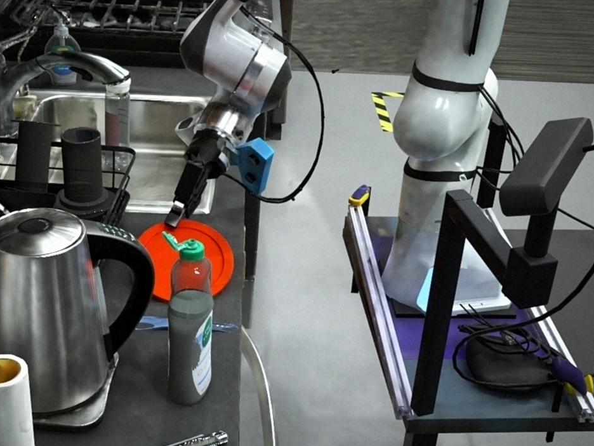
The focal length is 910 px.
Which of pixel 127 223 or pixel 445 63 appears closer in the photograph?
pixel 445 63

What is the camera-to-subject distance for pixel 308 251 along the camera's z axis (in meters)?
3.204

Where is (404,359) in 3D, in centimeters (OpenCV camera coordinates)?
(16.7, 21.2, 142.1)

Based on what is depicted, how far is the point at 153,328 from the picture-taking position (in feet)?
4.283

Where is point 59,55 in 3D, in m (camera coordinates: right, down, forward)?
(-0.447, -0.315, 1.700)

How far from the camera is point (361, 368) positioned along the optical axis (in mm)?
2654

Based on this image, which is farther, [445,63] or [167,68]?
[167,68]

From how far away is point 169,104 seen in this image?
2.063 meters

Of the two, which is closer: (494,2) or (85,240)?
(85,240)

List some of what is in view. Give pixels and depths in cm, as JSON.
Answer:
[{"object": "curved grey strip", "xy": [256, 363], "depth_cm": 138.8}, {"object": "gas stove", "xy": [158, 7], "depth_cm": 235.2}, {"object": "steel electric kettle", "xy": [29, 302], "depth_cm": 103.9}, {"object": "grey flanged cylinder", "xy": [30, 178], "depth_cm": 149.0}, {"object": "dish soap bottle", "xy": [183, 363], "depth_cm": 112.6}]

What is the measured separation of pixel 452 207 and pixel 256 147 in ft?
1.490

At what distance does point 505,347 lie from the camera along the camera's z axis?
1.422 meters

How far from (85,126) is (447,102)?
1.036 meters

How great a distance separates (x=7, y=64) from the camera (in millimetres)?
2197

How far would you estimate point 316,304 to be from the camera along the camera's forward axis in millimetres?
2920

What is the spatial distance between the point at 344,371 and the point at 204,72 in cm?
138.4

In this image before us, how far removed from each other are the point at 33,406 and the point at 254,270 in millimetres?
1472

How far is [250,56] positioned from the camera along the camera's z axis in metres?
1.436
